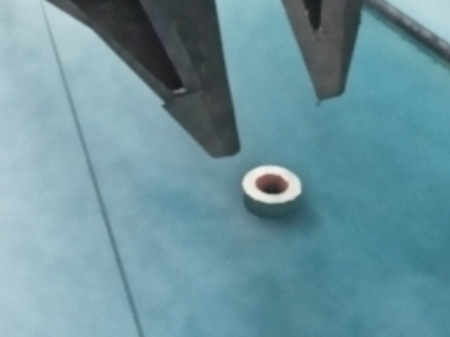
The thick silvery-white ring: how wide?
0.024 m
